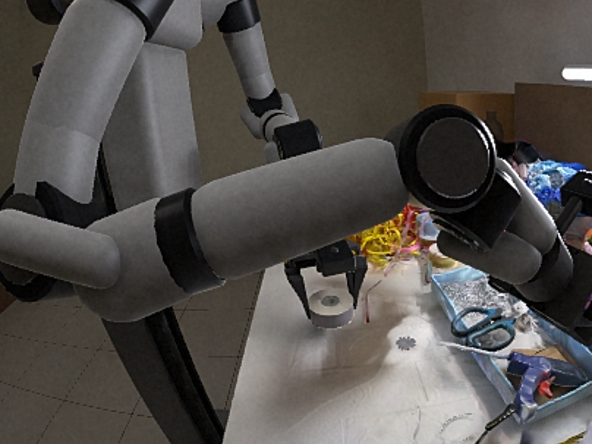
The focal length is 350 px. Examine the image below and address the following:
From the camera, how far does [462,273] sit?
0.575 m

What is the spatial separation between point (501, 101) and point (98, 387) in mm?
2019

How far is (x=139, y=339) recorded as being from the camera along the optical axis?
0.582 metres

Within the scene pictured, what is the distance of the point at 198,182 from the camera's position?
0.562 m

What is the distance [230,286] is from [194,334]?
48.0cm

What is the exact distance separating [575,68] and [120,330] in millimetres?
1018

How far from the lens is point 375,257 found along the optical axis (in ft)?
2.404

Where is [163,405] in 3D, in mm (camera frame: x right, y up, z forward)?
(-291, -393, 653)

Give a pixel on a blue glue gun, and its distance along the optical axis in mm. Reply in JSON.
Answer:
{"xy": [576, 377], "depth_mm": 301}

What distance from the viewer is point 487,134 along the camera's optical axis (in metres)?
0.180

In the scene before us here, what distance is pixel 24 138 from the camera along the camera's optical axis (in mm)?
200

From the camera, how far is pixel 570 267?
0.224 meters

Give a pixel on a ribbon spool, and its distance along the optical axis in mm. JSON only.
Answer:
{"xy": [333, 311], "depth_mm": 490}

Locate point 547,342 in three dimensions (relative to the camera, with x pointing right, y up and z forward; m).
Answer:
(0.363, -0.185, 0.402)

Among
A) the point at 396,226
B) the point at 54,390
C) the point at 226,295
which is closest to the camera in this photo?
the point at 396,226

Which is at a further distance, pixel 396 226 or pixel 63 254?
pixel 396 226

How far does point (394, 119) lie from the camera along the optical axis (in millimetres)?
2209

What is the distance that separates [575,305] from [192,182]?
1.702ft

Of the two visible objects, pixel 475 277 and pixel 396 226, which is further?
pixel 396 226
